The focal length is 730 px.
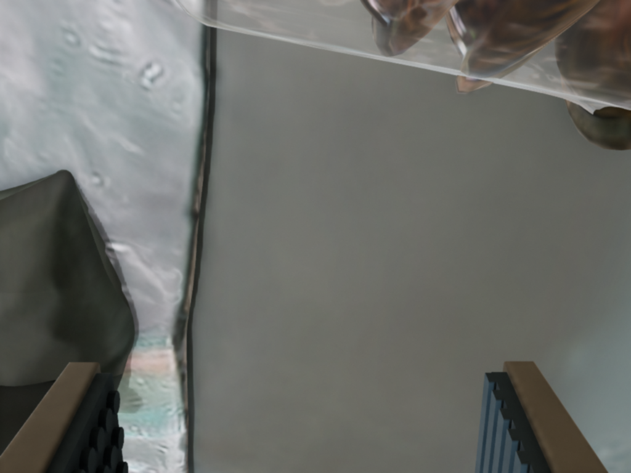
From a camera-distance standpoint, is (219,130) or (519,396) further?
(219,130)

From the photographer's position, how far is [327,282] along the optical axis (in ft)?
0.98

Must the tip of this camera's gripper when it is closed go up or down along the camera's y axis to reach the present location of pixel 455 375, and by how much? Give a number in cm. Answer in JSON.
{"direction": "down", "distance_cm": 3.6}

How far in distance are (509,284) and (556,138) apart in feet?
0.22

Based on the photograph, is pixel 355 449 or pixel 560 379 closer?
pixel 560 379

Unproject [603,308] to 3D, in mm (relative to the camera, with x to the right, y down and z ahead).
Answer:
(121, 30, 306)

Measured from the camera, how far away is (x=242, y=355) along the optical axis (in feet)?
1.06

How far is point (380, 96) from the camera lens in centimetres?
25.4

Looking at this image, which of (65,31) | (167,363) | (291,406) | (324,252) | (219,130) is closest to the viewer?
(65,31)

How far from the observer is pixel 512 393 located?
96mm

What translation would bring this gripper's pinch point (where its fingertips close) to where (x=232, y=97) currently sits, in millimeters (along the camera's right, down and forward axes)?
(-27, -75, 147)

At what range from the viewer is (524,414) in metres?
0.09

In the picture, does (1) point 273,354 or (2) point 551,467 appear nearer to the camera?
(2) point 551,467

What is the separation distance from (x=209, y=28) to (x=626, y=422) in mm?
262

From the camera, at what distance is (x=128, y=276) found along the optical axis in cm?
28.8

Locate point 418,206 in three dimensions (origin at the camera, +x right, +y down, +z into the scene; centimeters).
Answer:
(3.9, -1.1, 27.9)

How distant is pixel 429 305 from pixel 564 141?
0.09 meters

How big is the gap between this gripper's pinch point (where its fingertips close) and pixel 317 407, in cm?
23.9

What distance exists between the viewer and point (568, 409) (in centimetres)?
34.1

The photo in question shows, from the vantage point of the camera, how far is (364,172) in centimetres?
27.1

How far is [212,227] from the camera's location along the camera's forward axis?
285 millimetres

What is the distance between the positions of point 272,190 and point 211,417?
0.13 metres

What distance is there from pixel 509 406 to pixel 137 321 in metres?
0.23

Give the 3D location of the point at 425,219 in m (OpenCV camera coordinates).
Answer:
(0.043, -0.007, 0.282)

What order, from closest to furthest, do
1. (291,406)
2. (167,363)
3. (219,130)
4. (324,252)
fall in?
(219,130), (324,252), (167,363), (291,406)

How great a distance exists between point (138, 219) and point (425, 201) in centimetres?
10.8

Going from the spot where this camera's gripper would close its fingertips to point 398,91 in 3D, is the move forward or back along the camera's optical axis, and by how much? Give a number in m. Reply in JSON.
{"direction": "forward", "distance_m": 0.145}
